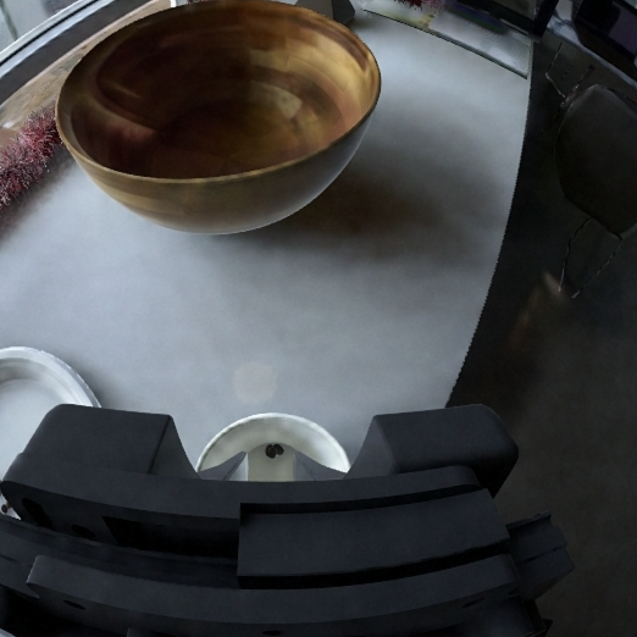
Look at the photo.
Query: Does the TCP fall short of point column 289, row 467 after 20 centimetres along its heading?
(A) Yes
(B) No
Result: B
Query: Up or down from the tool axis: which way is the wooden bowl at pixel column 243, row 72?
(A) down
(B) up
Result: B
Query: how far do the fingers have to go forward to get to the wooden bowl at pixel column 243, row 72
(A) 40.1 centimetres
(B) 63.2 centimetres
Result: A
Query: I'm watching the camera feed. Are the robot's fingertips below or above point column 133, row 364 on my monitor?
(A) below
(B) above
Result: A
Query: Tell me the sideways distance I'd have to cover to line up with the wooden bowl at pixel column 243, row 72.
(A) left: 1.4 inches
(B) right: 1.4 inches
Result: A
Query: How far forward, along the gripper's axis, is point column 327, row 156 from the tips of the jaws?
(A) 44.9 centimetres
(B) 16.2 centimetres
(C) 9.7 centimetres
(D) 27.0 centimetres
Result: B
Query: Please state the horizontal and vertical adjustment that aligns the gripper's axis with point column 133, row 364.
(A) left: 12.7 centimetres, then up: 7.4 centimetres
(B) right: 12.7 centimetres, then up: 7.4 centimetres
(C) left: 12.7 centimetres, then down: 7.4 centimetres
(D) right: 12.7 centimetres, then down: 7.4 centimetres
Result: C
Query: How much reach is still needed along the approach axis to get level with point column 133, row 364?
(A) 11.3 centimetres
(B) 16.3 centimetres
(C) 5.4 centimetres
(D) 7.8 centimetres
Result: B
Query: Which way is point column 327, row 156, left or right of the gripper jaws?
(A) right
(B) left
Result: A
